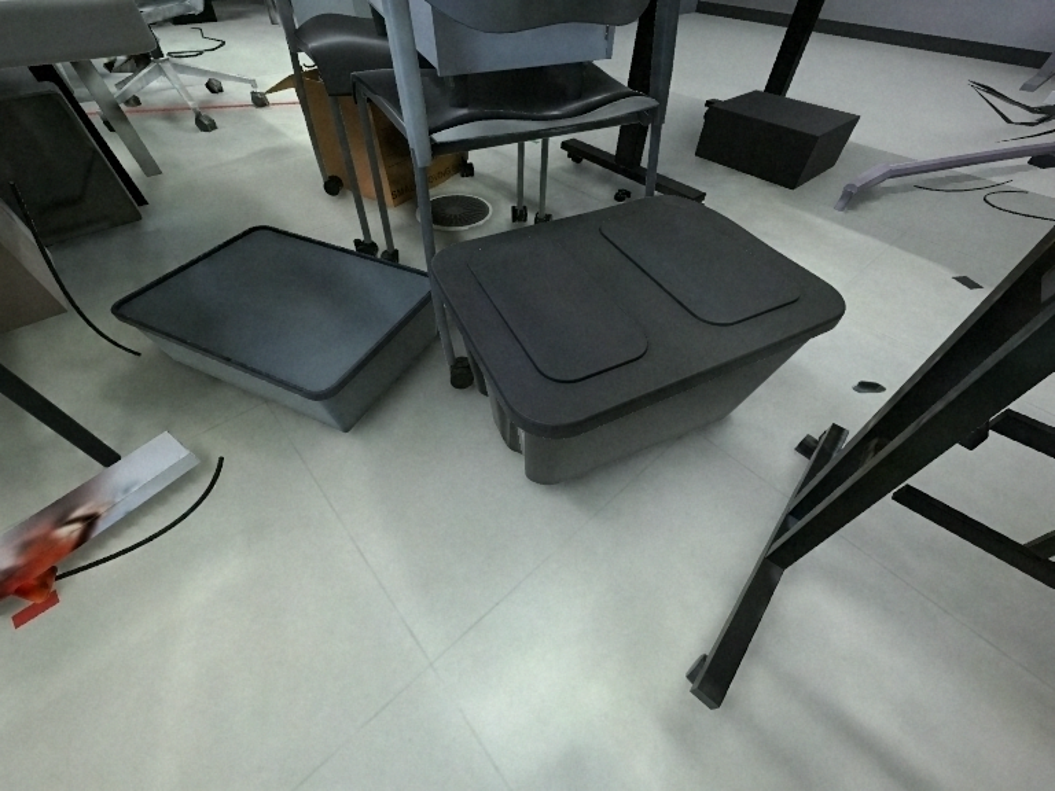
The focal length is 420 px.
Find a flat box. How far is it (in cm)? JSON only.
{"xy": [341, 334], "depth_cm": 78.9}
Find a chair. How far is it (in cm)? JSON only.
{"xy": [530, 110], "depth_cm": 75.2}
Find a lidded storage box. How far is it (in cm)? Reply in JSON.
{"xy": [565, 342], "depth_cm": 55.8}
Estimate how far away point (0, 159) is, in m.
1.05
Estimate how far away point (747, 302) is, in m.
0.62
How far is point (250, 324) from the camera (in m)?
0.80
